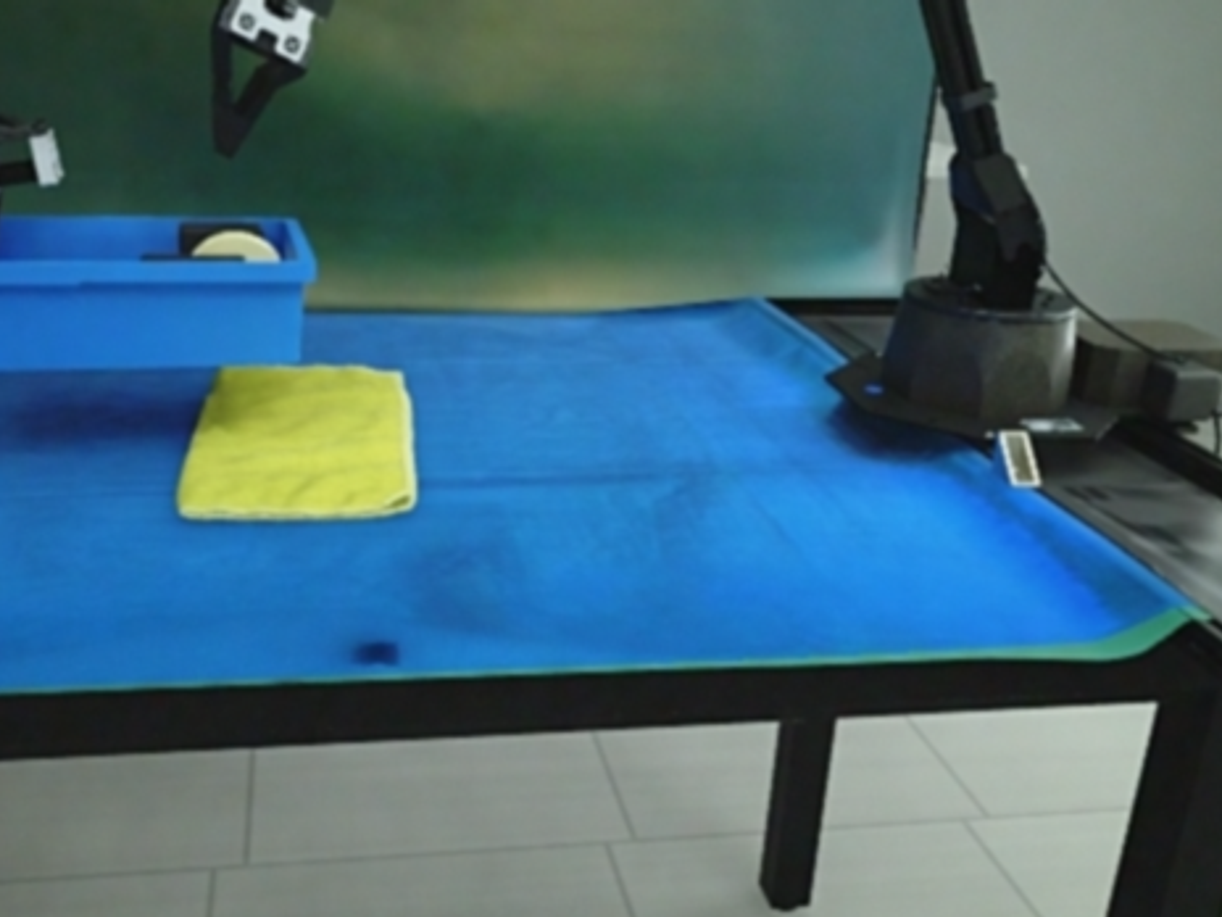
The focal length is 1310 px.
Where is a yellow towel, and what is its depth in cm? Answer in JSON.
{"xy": [304, 451], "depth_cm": 86.7}
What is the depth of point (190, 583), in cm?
70.2
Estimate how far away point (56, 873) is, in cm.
160.2
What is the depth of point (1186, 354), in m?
0.964
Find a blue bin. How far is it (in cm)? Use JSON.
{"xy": [164, 306], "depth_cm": 83.6}
